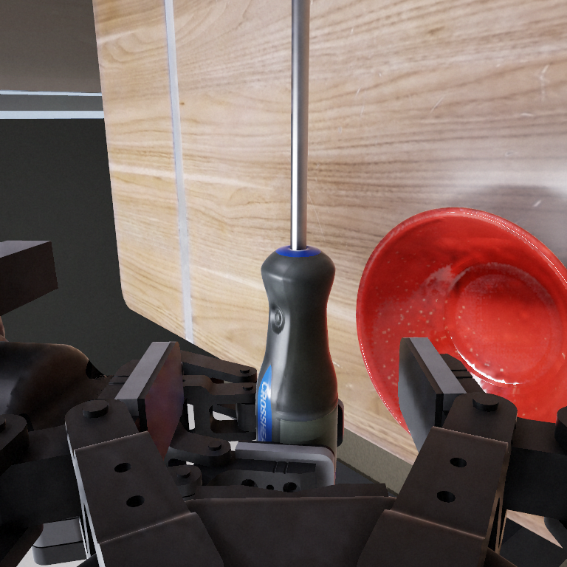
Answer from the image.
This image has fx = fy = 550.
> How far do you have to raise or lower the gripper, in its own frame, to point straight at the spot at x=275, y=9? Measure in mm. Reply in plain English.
The up/down move of the end effector in its own frame that lines it up with the spot at x=275, y=9 is 169 mm up.
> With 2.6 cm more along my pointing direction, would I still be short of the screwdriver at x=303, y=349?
Yes.
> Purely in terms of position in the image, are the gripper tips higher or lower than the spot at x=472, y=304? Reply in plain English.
In the image, the gripper tips appear lower than the spot at x=472, y=304.
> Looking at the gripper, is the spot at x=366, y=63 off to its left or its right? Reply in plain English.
Relative to the end effector, the spot at x=366, y=63 falls on the right.
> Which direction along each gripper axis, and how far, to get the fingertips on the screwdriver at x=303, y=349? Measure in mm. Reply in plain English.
In the end effector's own frame, reaching the screwdriver at x=303, y=349 takes a move of 5 mm to the right, 12 mm down and 47 mm forward.
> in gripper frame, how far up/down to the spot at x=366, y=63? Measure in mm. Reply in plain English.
The up/down move of the end effector in its own frame that lines it up with the spot at x=366, y=63 is 116 mm up.
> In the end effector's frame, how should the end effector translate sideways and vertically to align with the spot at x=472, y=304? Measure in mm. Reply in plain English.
The alignment correction needed for the spot at x=472, y=304 in the gripper's frame is 127 mm to the right and 49 mm down.
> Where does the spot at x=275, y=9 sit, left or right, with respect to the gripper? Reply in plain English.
Horizontally, the spot at x=275, y=9 is offset from the gripper to the left.
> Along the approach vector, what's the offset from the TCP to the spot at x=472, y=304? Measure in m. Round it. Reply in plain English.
The along-axis distance from the fingertips to the spot at x=472, y=304 works out to 0.22 m.
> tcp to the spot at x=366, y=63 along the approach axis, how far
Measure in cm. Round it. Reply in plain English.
The gripper's remaining advance to be level with the spot at x=366, y=63 is 30 cm.
